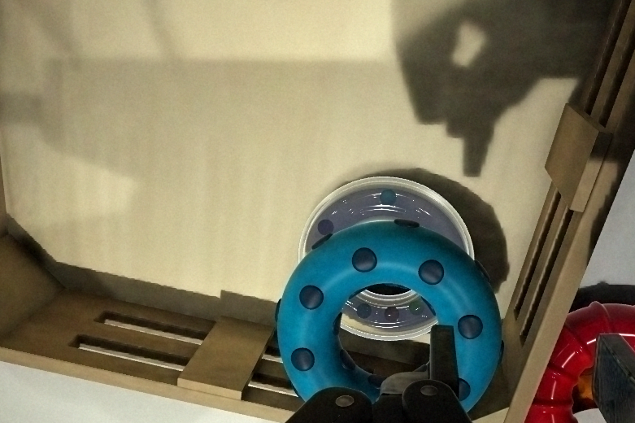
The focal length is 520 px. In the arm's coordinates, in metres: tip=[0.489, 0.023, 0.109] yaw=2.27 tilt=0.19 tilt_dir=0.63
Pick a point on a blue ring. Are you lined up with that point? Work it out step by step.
Blue ring: at (301, 322)
Where the gripper would land: (493, 230)
Gap right in the picture ≈ -0.083 m
Gap up in the picture ≈ -0.021 m
Picture right, in the arm's axes = (cos(yaw), sin(yaw)) = (cos(2.27), sin(2.27)) = (-0.644, 0.765)
Picture up, in the arm's axes = (-sin(yaw), cos(yaw)) = (-0.765, -0.644)
Move = gap right · picture right + gap up · picture up = -0.083 · (-0.644, 0.765) + (-0.021) · (-0.765, -0.644) = (0.070, -0.050) m
New position = tip + move = (0.489, 0.023) + (0.070, -0.050) = (0.559, -0.027) m
Length of the move = √(0.070² + (-0.050)²) = 0.086 m
Lined up (within 0.02 m)? 0.086 ≥ 0.02, so no
